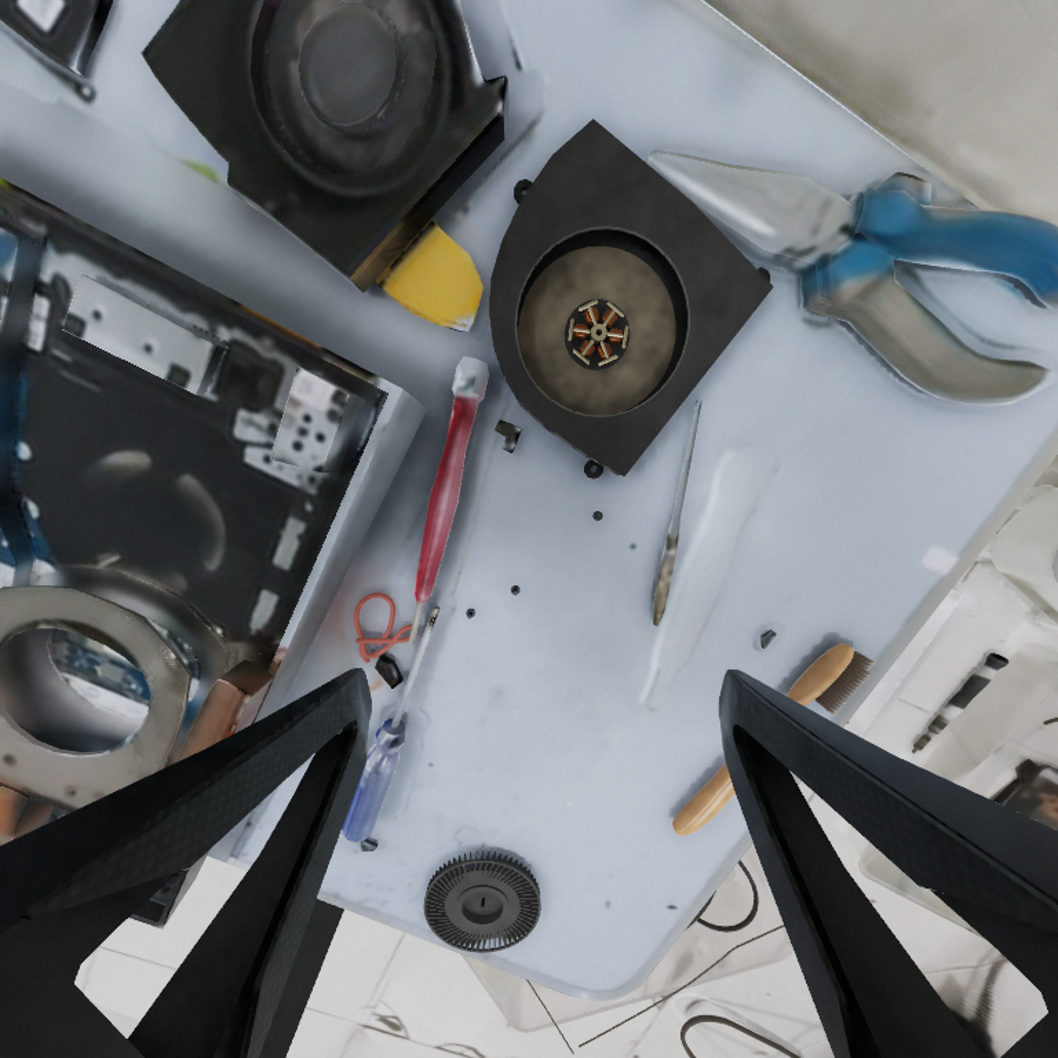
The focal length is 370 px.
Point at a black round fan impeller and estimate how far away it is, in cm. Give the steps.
Location: (481, 896)
Endpoints: (424, 902), (541, 902)
Span in pixels = 541 - 424 = 117 px
Actual span ≈ 5.9 cm
Depth = focal length * actual span / span in pixels = 370 * 5.9 / 117 = 18.7 cm
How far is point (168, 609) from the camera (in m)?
0.133
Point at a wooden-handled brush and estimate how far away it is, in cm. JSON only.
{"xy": [834, 686], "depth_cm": 15.9}
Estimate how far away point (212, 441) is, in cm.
11.7
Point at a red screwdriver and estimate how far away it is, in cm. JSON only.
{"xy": [434, 537], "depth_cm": 14.4}
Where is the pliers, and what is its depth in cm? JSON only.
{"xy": [860, 250], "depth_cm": 12.5}
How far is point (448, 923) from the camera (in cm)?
18.7
